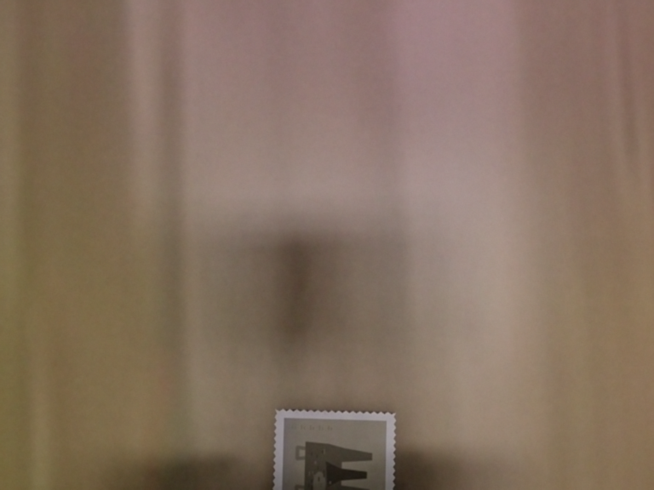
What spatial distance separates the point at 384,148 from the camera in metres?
0.137

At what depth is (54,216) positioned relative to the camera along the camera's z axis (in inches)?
5.42

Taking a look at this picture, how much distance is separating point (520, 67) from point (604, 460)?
0.101m

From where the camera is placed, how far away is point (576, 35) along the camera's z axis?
13.7 cm

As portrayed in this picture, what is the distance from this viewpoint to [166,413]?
0.442 ft

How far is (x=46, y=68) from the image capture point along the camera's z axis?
0.458 feet

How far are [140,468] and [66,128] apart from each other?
8.9 cm

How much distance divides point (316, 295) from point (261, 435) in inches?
1.47

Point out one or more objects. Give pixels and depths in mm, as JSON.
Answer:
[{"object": "grey-beige stamp", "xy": [324, 440], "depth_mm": 131}]

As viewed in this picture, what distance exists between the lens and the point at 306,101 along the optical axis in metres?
0.138

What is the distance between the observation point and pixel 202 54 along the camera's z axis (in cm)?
13.9

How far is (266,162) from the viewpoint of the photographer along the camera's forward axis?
0.137 metres

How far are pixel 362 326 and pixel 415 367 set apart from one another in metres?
0.017

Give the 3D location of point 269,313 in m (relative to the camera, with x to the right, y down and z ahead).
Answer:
(-0.015, 0.017, 0.135)

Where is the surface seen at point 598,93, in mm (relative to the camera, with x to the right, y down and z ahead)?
(69, -39, 136)
